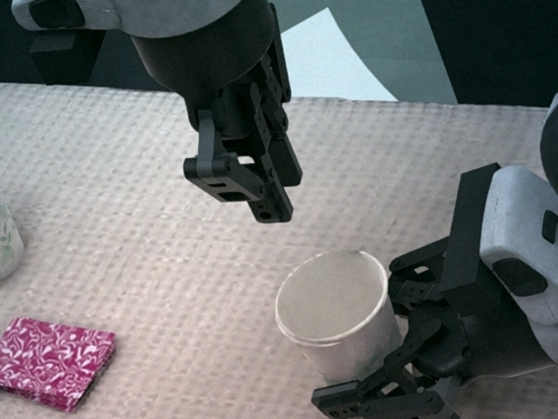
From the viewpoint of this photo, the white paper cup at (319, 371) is 4.5ft away.
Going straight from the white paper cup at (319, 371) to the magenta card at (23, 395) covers 0.8ft.
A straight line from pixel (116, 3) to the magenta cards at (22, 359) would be 1.5ft long.
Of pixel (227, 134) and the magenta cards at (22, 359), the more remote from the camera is the magenta cards at (22, 359).
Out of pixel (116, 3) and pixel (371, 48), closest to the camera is pixel (116, 3).
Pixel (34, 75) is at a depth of 6.5ft.
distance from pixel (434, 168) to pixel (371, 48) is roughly 3.8ft
